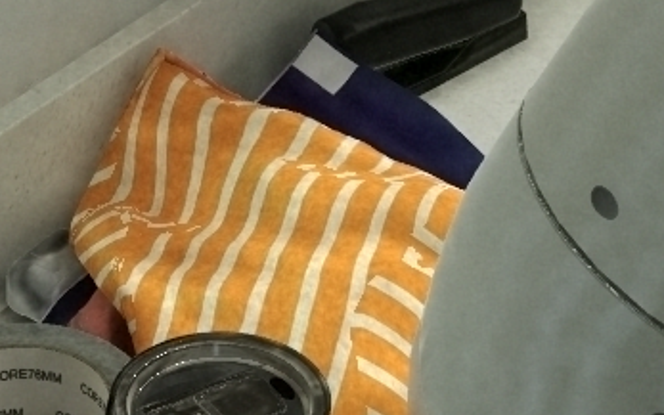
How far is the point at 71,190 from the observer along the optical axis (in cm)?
148.2

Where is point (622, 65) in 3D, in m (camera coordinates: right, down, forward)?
(0.061, -0.030, 0.618)

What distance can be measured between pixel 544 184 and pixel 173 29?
883mm

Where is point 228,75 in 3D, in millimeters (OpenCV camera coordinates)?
(-55, -70, 1564)

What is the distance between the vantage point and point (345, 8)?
5.186ft

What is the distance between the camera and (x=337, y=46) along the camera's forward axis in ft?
5.04

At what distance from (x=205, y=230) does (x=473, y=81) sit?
282mm

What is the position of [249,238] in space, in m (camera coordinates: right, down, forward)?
(-0.039, 0.014, 1.389)

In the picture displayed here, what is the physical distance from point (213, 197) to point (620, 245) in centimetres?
81.9

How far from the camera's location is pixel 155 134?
1.46 meters

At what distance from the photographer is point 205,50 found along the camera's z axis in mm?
1536

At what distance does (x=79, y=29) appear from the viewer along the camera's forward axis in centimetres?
146.1

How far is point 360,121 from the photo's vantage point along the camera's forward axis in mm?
1504

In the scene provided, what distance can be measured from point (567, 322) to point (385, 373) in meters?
0.70

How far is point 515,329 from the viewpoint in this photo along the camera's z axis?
2.102 feet

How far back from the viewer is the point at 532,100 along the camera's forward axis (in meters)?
0.65
